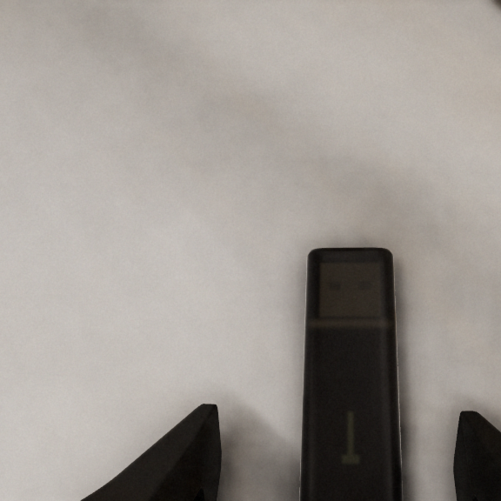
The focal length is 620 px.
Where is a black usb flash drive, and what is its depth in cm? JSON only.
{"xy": [346, 458], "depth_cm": 10.9}
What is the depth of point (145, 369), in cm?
12.7
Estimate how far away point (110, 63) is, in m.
0.164
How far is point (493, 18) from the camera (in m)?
0.166
